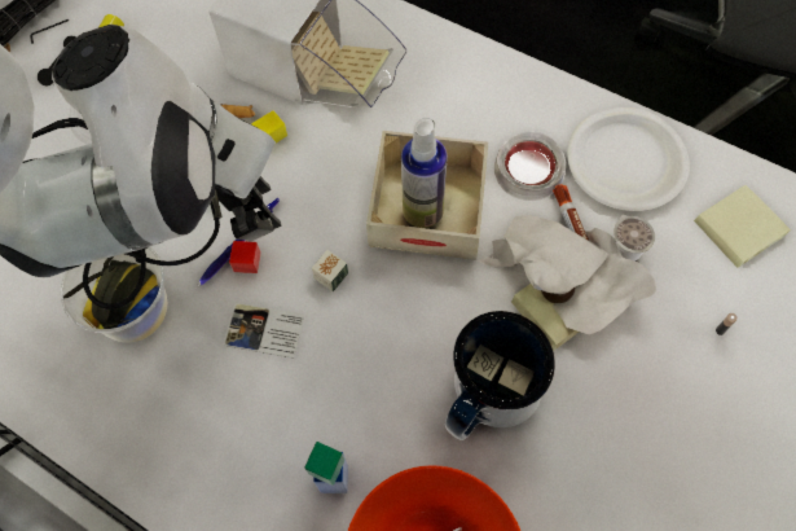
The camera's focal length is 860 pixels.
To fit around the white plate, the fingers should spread 14.9 cm.
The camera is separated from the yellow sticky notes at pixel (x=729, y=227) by 104.4 cm.
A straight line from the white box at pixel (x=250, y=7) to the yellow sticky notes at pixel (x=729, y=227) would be 64.8 cm long.
